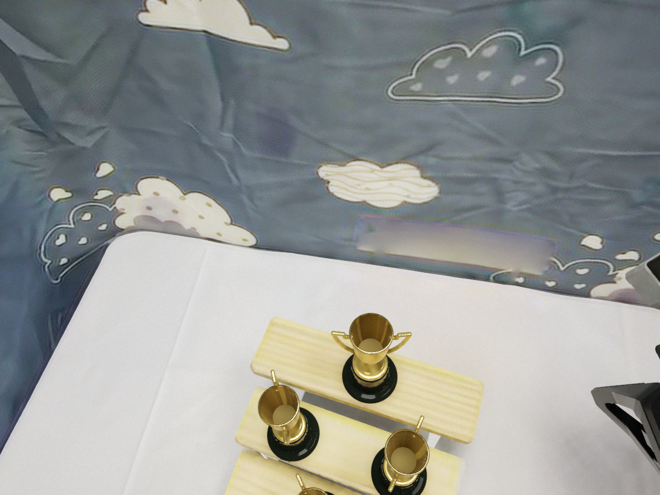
From the camera, how far is the gold trophy at pixel (406, 463)? A rough figure will do. Say it as you would aloud. thirty-nine centimetres
From the camera, how far is the surface at (490, 294)? A rough figure will do. Say it as you would aloud. sixty-three centimetres
From the camera, how far is the surface at (169, 484)? A rough figure will do. Say it as you would aloud. fifty-three centimetres
